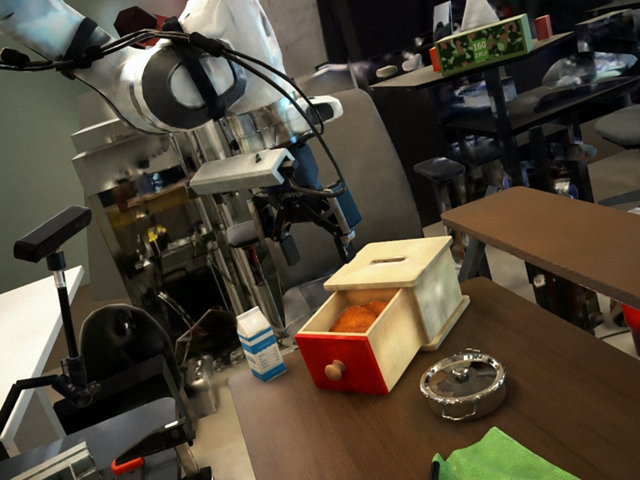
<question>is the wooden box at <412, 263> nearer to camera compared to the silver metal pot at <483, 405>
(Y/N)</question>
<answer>N</answer>
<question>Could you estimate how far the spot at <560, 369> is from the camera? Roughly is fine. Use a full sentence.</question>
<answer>Looking through the camera, the spot at <560, 369> is about 30 in away.</answer>
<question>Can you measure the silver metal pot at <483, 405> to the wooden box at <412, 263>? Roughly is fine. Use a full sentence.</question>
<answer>The actual distance between the silver metal pot at <483, 405> and the wooden box at <412, 263> is close to 10 in.</answer>
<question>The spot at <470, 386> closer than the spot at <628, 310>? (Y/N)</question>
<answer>Y</answer>
